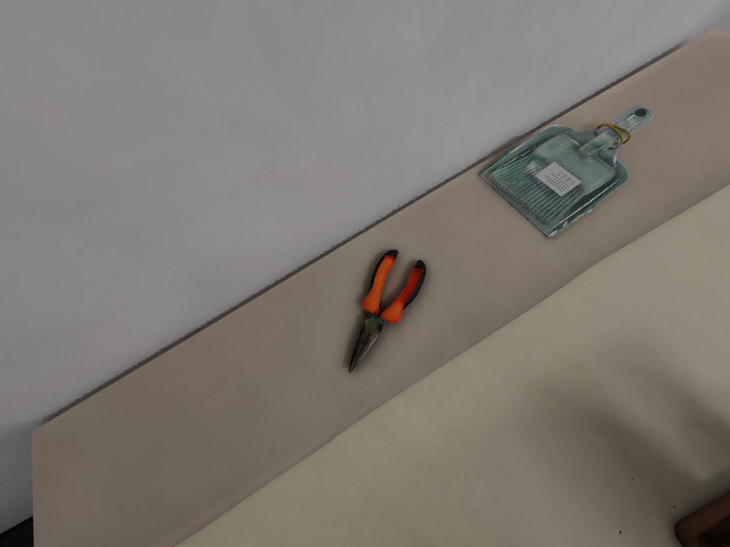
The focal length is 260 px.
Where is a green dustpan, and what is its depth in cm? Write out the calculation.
Location: (559, 188)
Edges: (552, 125), (602, 200)
Size in pixels = sqrt((602 - 552)^2 + (200 - 125)^2) = 90 px
Real size: about 12.3 cm
Distance from the camera = focal length * real size / size in pixels = 260 * 12.3 / 90 = 35.5 cm
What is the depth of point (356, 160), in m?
0.263
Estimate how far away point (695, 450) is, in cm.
24.1
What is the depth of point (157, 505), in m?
0.283
